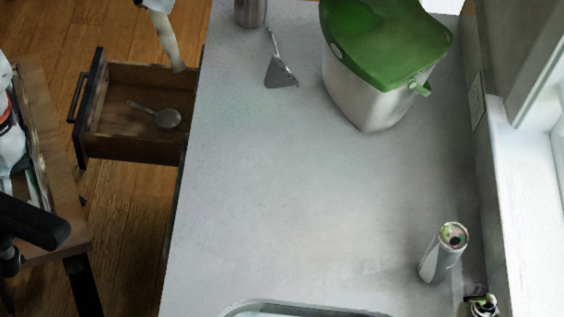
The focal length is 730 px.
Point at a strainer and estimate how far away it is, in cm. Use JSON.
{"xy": [283, 75], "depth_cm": 164.3}
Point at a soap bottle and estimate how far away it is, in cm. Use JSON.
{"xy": [479, 315], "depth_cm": 122.5}
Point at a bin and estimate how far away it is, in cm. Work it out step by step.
Position in the image: (374, 95)
Edges: (326, 87), (422, 6)
Apparent size = √((422 - 326)² + (87 - 6)²) = 126 px
Physical size ≈ 27.3 cm
Distance from the camera = focal length × physical size / apparent size = 730 × 27.3 / 126 = 158.2 cm
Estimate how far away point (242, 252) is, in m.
1.453
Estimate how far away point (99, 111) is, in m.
2.003
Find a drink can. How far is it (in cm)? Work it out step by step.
Position in the image: (441, 259)
Edges: (430, 245), (457, 261)
Apparent size = √((457 - 430)² + (261 - 245)²) = 31 px
Physical size ≈ 5.5 cm
Distance from the camera = focal length × physical size / apparent size = 730 × 5.5 / 31 = 129.5 cm
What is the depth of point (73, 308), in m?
2.346
